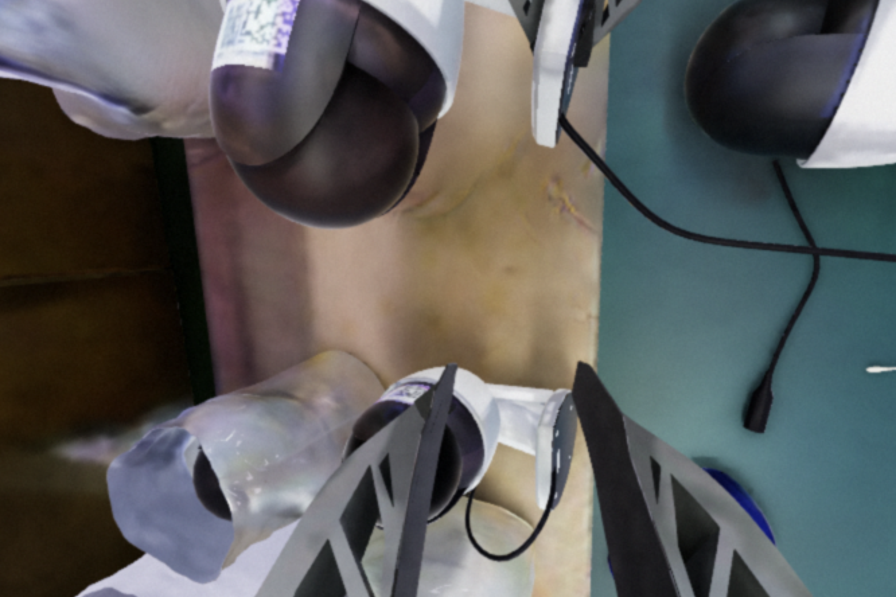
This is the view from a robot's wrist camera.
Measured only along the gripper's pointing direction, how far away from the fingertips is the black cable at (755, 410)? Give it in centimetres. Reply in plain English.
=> For the fingertips to be even with the black cable at (755, 410), the arm must advance 12.7 cm.
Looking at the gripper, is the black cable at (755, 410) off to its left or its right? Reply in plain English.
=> The lateral correction needed for the black cable at (755, 410) is to the right.
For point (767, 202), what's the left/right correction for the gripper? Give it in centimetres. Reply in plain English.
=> For the fingers to line up with point (767, 202), the hand should shift 21.8 cm to the right.
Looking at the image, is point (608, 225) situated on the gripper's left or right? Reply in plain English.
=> To center on point (608, 225), the arm must translate right.
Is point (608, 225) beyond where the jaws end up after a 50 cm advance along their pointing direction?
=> Nope
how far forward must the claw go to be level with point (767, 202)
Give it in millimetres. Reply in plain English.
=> The forward distance from the fingertips along the gripper's axis to point (767, 202) is 224 mm.
